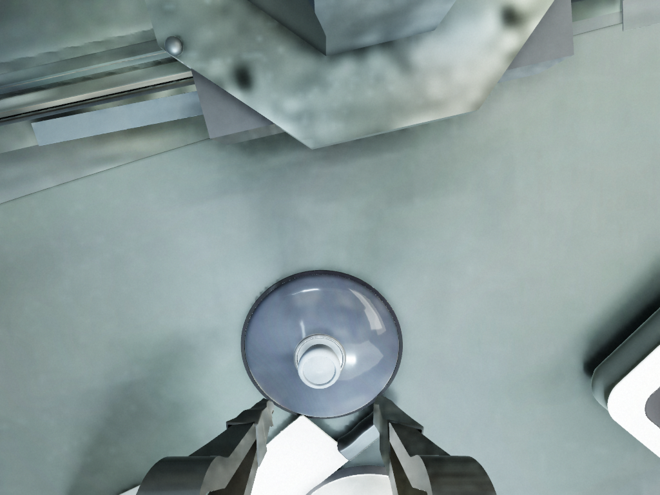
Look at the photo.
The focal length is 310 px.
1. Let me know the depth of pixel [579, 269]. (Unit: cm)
21.8
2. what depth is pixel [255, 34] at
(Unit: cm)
14.7
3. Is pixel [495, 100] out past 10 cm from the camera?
yes
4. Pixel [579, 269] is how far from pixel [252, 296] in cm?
22.8
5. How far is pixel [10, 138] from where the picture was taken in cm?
20.3
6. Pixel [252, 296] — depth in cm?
22.3
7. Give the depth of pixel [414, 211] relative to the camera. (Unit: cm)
21.0
